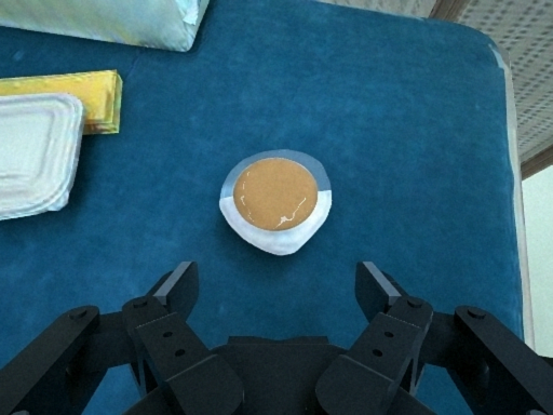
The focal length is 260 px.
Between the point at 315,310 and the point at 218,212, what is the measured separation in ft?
0.396

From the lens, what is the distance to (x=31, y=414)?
0.205ft

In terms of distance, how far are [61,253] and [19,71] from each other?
0.241 m

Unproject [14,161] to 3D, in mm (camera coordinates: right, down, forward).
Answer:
(-229, -40, 231)

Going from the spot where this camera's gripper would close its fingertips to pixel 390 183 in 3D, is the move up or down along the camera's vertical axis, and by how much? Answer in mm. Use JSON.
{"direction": "up", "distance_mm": 61}

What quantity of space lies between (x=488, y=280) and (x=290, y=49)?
0.321 meters

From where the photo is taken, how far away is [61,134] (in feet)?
0.782

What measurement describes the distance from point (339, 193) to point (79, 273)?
24.0 cm

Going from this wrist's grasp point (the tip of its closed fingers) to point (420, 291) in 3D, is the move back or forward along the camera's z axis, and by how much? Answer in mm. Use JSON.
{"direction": "forward", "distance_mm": 72}

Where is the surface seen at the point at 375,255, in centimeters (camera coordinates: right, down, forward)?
(8.7, 4.2, 23.2)

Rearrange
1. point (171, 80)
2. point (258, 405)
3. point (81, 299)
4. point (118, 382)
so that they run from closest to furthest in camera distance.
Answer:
point (258, 405)
point (118, 382)
point (81, 299)
point (171, 80)

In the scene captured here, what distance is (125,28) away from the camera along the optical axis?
0.990ft

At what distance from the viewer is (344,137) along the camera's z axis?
27.8 cm

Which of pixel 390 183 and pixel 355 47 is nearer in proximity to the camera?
pixel 390 183

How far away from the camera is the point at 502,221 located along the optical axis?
0.802ft

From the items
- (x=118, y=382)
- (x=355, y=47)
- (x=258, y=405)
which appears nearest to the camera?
(x=258, y=405)

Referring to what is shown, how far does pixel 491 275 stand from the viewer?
0.226 m

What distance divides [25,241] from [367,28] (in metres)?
0.441

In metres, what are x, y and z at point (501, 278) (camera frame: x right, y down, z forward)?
(0.192, 0.060, 0.225)

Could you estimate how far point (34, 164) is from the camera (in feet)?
0.754

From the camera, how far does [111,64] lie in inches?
12.38

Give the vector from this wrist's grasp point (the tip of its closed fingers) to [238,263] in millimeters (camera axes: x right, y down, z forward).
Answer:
(-33, 11, 79)

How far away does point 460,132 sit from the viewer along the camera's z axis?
0.281 m

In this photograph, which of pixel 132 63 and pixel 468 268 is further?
pixel 132 63

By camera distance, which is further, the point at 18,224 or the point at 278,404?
the point at 18,224

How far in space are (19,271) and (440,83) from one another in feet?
1.510

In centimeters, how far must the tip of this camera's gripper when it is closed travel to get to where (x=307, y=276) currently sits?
8.3
